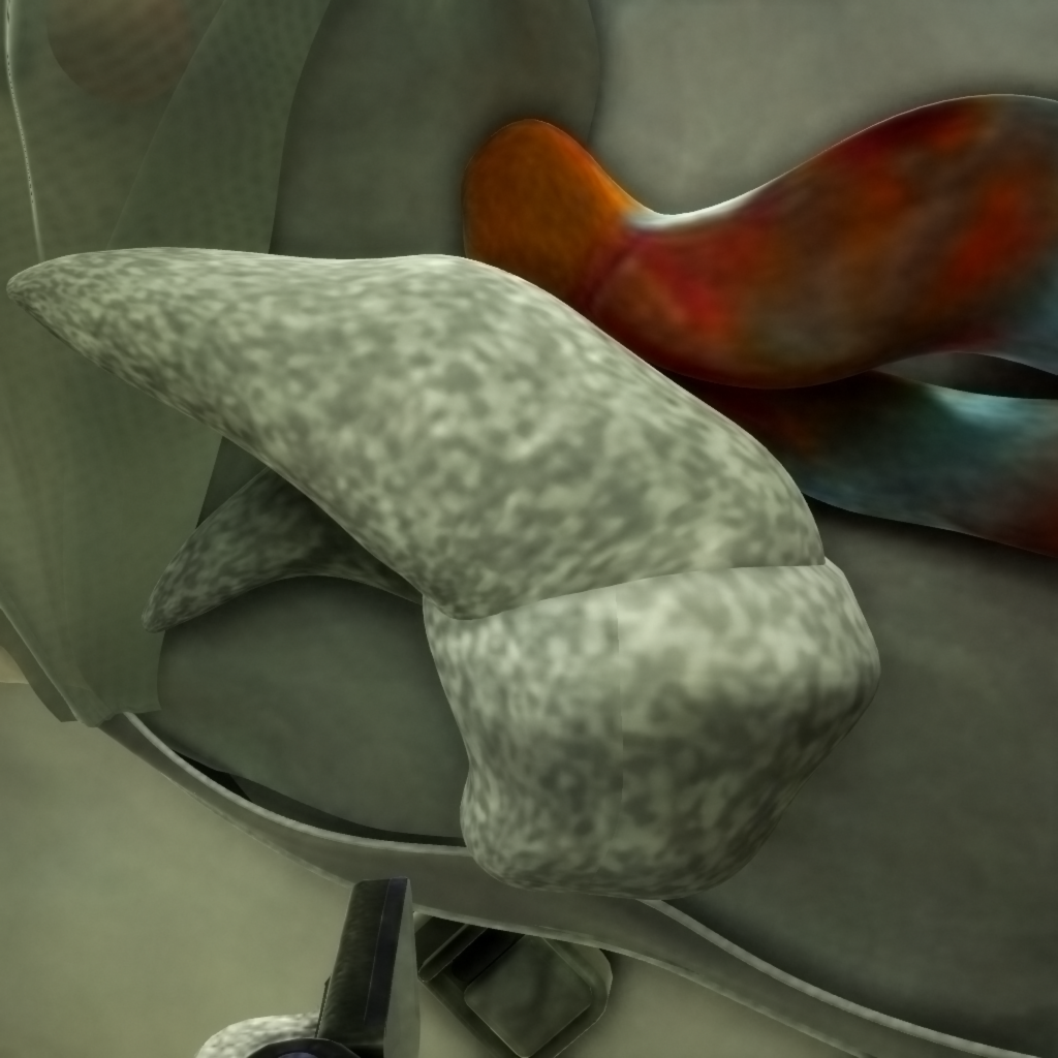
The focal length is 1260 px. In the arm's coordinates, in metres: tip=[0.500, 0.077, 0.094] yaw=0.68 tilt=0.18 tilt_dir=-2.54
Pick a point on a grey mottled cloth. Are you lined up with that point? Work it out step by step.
Grey mottled cloth: at (581, 490)
Spot straight below the gripper: (753, 803)
Error right in the picture ≈ -0.025 m
Error up in the picture ≈ 0.050 m
Picture right, in the arm's axes = (cos(yaw), sin(yaw)) = (cos(0.68), sin(0.68)) = (0.778, 0.629)
Picture up, in the arm's axes = (-sin(yaw), cos(yaw)) = (-0.629, 0.778)
Move = error right · picture right + error up · picture up = -0.025 · (0.778, 0.629) + 0.050 · (-0.629, 0.778) = (-0.051, 0.023) m
New position = tip + move = (0.500, 0.077) + (-0.051, 0.023) = (0.449, 0.100) m
Length of the move = √((-0.051)² + 0.023²) = 0.056 m
Lined up (within 0.02 m)? 0.056 ≥ 0.02, so no
